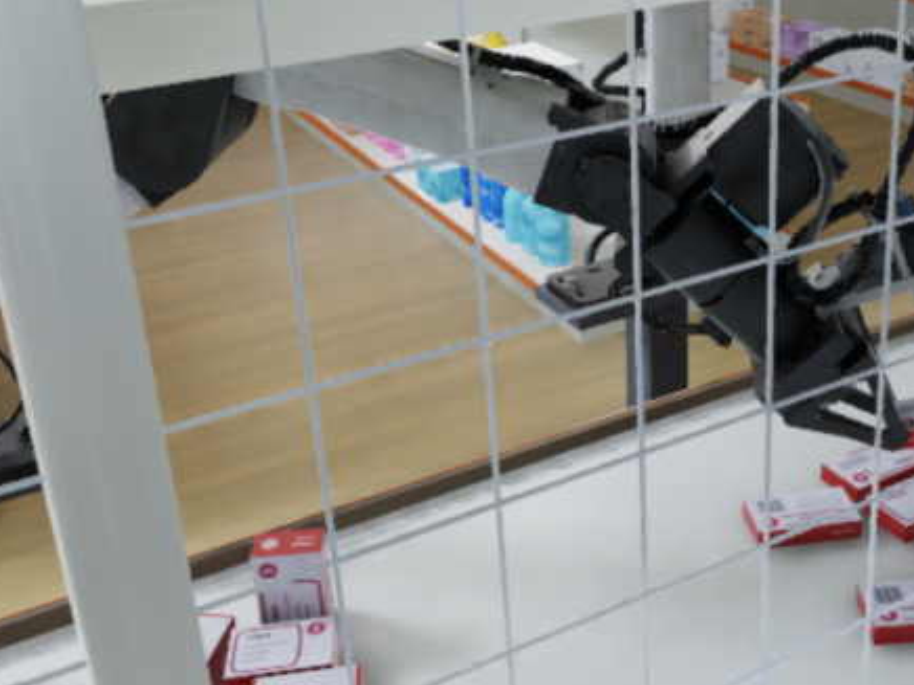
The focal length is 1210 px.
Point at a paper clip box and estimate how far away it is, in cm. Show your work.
Location: (315, 637)
Endpoints: (226, 667), (339, 651)
Apparent size = sqrt((339 - 226)^2 + (667 - 651)^2) = 114 px
Real size ≈ 5.7 cm
Depth = focal length * real size / apparent size = 1210 * 5.7 / 114 = 60.5 cm
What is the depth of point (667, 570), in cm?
72.0
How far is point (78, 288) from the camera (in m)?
0.31
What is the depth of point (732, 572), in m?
0.72
